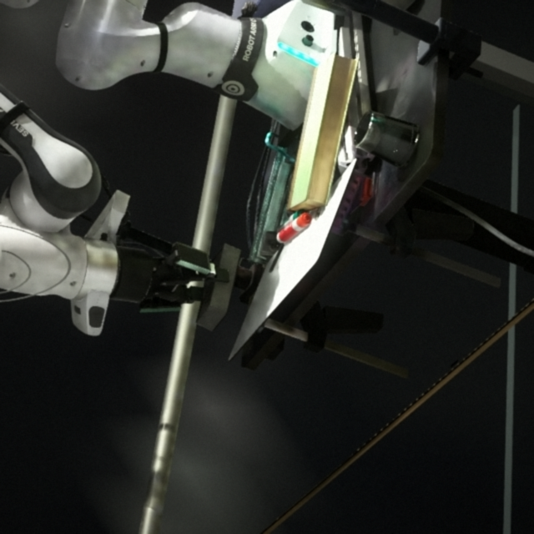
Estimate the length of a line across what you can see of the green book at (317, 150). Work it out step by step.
Physical size: about 22.5 cm
Endpoints: (305, 209), (338, 55)
Apparent size = sqrt((338 - 305)^2 + (209 - 55)^2) = 157 px
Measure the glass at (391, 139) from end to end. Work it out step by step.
Physical size: about 8.9 cm
Endpoints: (356, 128), (415, 148)
Apparent size = sqrt((415 - 356)^2 + (148 - 128)^2) = 62 px
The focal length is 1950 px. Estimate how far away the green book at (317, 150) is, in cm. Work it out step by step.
Depth = focal length * physical size / apparent size = 1950 * 22.5 / 157 = 279.5 cm
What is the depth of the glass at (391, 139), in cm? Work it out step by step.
Depth = focal length * physical size / apparent size = 1950 * 8.9 / 62 = 279.9 cm
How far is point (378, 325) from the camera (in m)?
2.955
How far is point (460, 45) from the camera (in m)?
2.660
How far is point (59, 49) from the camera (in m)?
2.829
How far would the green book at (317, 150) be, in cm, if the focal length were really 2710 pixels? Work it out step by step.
Depth = focal length * physical size / apparent size = 2710 * 22.5 / 157 = 388.4 cm
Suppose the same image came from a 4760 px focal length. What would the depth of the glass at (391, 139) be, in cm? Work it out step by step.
Depth = focal length * physical size / apparent size = 4760 * 8.9 / 62 = 683.3 cm
